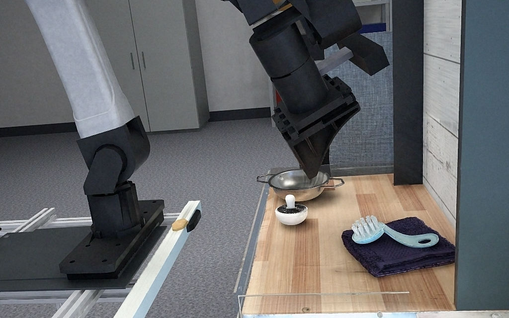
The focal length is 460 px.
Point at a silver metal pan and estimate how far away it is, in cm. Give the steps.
Position in the image: (288, 184)
Edges: (271, 187), (343, 181)
Apparent span = √((343 − 271)² + (187 − 181)²) = 72 px
Physical span ≈ 11.2 cm
Depth = focal length × physical span ÷ apparent span = 460 × 11.2 ÷ 72 = 71.6 cm
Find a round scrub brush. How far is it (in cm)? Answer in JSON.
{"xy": [368, 230], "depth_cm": 53.8}
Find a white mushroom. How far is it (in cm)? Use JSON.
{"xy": [295, 217], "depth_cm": 62.5}
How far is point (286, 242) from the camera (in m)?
0.595
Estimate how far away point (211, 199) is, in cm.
246.6
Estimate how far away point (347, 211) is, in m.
0.671
